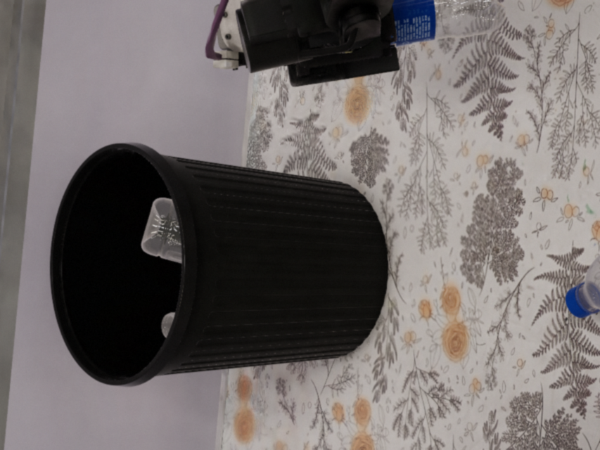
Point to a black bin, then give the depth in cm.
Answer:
(243, 248), 234.6 cm

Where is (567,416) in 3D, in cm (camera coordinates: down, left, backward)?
(17.9, -25.0, -226.7)

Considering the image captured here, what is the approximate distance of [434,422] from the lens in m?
2.41

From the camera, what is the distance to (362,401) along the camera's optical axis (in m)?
2.50

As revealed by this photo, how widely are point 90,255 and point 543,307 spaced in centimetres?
48.7

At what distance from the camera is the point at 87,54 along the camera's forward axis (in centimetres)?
259.3

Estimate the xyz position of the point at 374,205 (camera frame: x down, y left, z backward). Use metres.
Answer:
(-0.020, -0.077, -2.497)

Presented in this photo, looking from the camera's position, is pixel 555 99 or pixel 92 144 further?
pixel 92 144

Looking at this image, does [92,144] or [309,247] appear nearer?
[309,247]

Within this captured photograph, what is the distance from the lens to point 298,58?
6.870 feet

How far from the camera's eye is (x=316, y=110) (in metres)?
2.58

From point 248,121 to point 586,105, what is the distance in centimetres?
54.1

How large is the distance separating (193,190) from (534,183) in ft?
1.07

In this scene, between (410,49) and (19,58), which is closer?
(19,58)

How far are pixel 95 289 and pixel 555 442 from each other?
0.52 meters

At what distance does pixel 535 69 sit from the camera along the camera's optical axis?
2.31 meters

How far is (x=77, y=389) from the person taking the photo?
2.62 meters

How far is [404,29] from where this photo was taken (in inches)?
88.78
